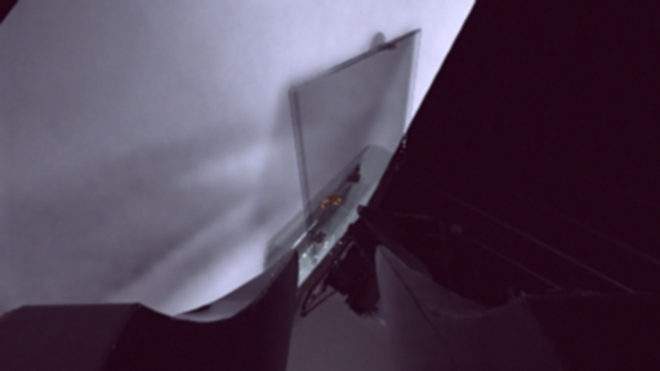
Q1. What's the depth to pixel [533, 320] in cm? Just the number.
A1. 3.3

Q2. What's the depth to pixel [152, 116] in cm? Just the number.
A2. 8.2

Q3. What's the depth to pixel [307, 62] in cm? Just the number.
A3. 13.5

